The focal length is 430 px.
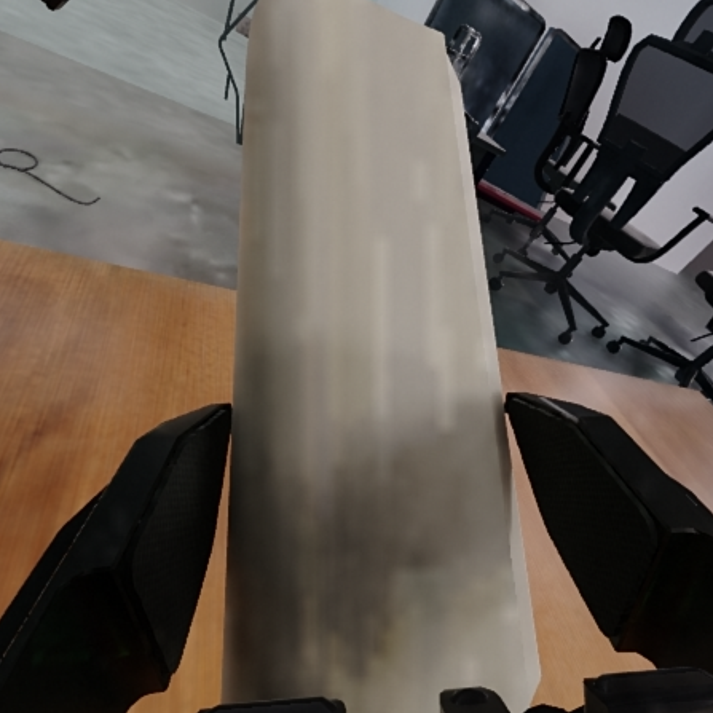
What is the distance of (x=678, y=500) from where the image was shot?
58mm

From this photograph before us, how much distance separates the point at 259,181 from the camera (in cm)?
9.5

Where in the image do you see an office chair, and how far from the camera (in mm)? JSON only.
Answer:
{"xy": [656, 82], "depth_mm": 1422}

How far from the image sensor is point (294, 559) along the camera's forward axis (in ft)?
0.233

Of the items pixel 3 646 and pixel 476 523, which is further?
pixel 476 523

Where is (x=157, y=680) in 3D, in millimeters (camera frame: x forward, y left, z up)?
(64, 29, -47)

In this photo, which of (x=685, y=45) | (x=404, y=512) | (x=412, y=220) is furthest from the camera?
(x=685, y=45)

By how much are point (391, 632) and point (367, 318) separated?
56mm

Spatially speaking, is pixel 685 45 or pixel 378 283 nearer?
pixel 378 283

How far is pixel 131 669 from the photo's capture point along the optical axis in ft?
0.203

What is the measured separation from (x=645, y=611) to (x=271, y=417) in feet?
0.219

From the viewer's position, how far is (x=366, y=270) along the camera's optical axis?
0.089 metres

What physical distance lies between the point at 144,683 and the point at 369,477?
44 millimetres

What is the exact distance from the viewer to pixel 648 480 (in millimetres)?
62

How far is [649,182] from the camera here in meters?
1.570

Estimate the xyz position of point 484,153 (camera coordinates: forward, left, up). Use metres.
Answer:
(1.327, -0.403, 0.638)

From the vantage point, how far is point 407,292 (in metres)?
0.091

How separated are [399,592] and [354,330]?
0.047 metres
